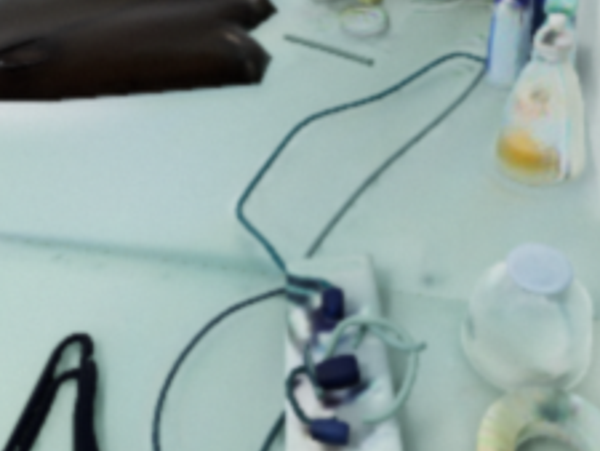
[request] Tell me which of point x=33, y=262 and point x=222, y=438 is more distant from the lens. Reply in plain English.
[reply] Seen from the camera, of point x=33, y=262 and point x=222, y=438 the further one is point x=33, y=262.
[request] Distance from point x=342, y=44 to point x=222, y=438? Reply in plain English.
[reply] A straight line from point x=222, y=438 to point x=342, y=44 would be 27.9 inches long.
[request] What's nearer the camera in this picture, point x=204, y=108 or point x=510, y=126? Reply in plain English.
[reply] Of point x=204, y=108 and point x=510, y=126, the lower depth value goes to point x=510, y=126.
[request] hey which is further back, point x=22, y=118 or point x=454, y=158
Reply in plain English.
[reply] Of point x=22, y=118 and point x=454, y=158, the camera is farther from point x=22, y=118.
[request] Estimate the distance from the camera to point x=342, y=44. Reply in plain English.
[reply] The camera's distance to point x=342, y=44 comes out to 40.8 inches.
